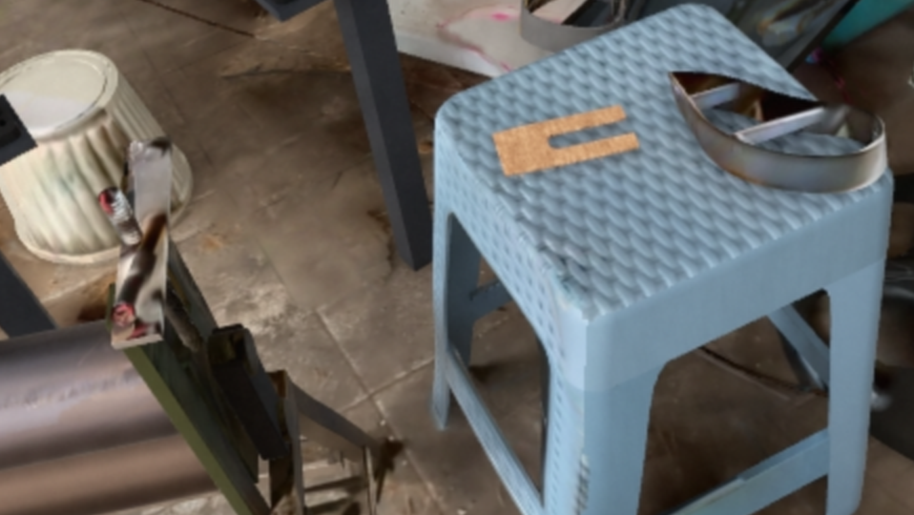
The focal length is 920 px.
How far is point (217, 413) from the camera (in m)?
0.639
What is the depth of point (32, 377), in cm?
59.2
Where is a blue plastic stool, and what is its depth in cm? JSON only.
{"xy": [715, 255], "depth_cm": 64.2}
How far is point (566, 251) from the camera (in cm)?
65.8
